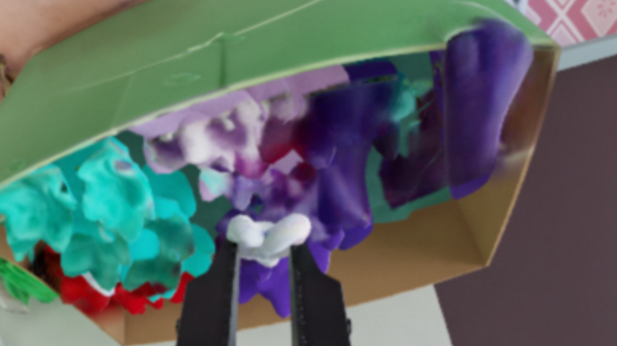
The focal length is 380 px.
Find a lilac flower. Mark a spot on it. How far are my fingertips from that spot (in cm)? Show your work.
Where the fingertips would meet: at (264, 228), depth ≈ 13.9 cm
Lilac flower: at (200, 131), depth ≈ 13.0 cm
Forward = object depth − fingertip depth = 13.0 − 13.9 = -0.9 cm
Right of the fingertips ≈ -2.2 cm
Down from the fingertips ≈ -3.5 cm
Distance = √(forward² + right² + down²) = √((-0.9)² + (-2.2)² + (-3.5)²) = 4.2 cm
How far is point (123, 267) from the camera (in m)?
0.166
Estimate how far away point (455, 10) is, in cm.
8.6
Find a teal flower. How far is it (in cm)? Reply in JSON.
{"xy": [24, 204], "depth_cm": 12.2}
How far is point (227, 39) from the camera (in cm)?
11.9
